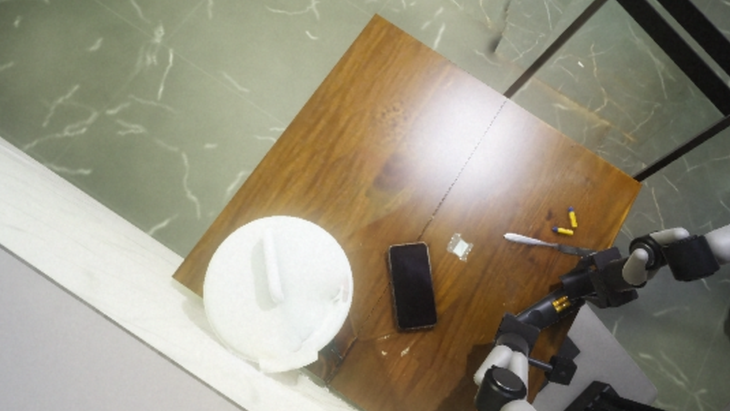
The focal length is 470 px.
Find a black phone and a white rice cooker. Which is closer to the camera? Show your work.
Black phone: at (416, 275), depth ≈ 94.9 cm
White rice cooker: at (306, 298), depth ≈ 69.9 cm
Depths: 69.9 < 94.9
Closer to the camera: white rice cooker
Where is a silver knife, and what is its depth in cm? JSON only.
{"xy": [571, 250], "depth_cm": 100.8}
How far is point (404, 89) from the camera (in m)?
1.057
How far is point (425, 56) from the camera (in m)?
1.082
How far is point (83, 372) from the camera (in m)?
0.346
